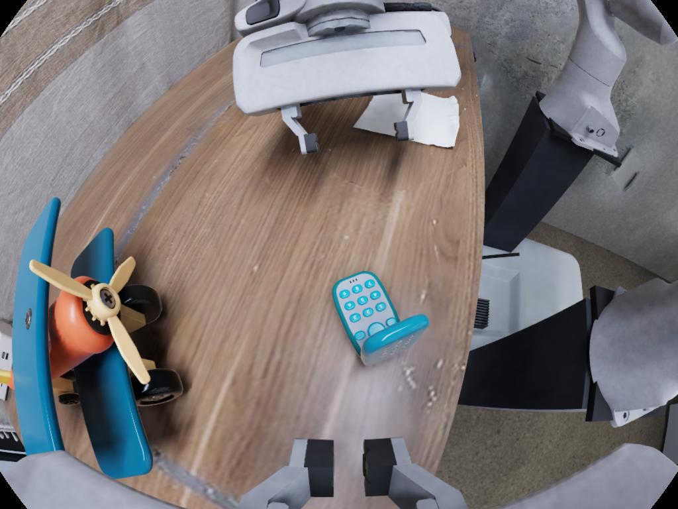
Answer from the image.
How far does the teal flip phone at 370,322 lie from the point of view of this shot, in inches? 9.7 inches.
I'd like the distance from the camera to point 485,209. Give it in inches. 30.2 inches.
Which is nearer in depth, point 352,59 or point 254,153? Point 352,59.
Which is nearest the camera out of point 553,366 and point 57,350? Point 57,350.
Distance from camera to point 301,342: does it exceed 20 inches? Reply YES or NO. NO.
What is the true 3D distance from the teal flip phone at 370,322 to point 254,153, in inches? 11.4 inches.
